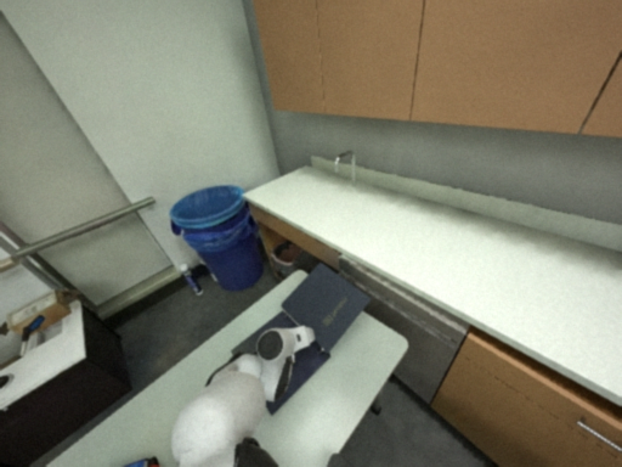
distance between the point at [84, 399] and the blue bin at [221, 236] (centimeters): 121
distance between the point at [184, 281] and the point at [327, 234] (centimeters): 168
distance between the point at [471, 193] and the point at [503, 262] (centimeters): 39
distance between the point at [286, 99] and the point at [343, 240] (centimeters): 89
